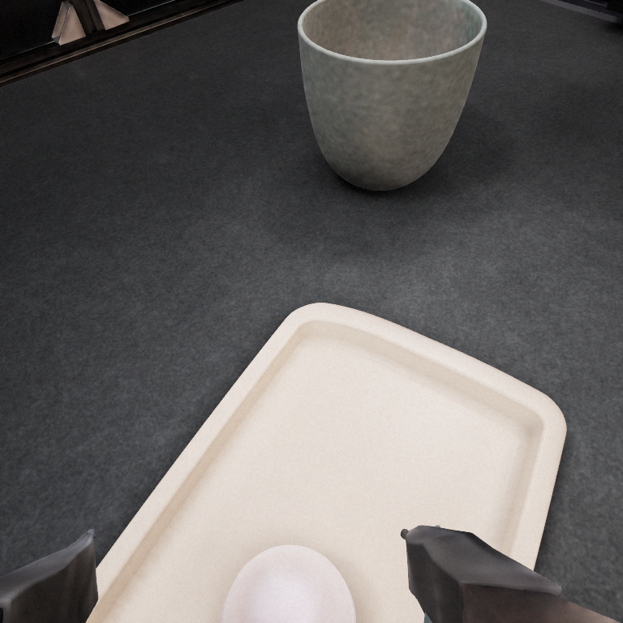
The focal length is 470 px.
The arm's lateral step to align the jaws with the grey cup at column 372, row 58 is 5 cm to the right.
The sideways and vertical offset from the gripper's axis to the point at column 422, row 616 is 5 cm to the right and 7 cm down.
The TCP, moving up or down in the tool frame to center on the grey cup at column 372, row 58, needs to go 19 cm up.
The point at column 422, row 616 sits 11 cm from the gripper's fingertips.
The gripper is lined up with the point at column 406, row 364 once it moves 6 cm to the right and 1 cm up.
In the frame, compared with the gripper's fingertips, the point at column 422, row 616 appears lower.
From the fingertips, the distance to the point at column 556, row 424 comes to 16 cm.
